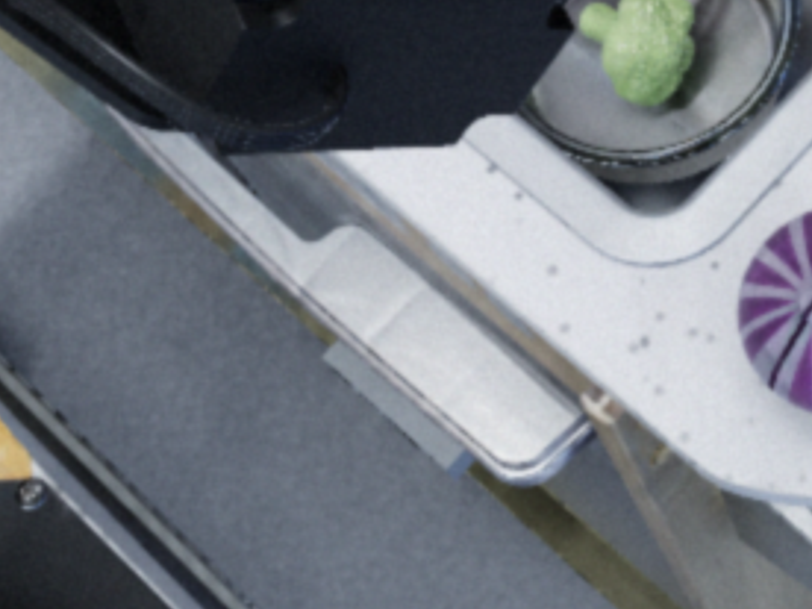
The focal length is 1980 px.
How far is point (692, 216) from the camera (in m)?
0.56
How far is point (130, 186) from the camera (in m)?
1.24
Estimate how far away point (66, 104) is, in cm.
125.0
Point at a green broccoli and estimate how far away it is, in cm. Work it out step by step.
Pixel: (645, 57)
Edges: (603, 66), (693, 16)
Span in pixels = √((693 − 603)² + (66 − 16)²) = 103 px
Physical span ≈ 3.3 cm
Depth = focal length × physical span ÷ span in pixels = 1980 × 3.3 ÷ 103 = 63.4 cm
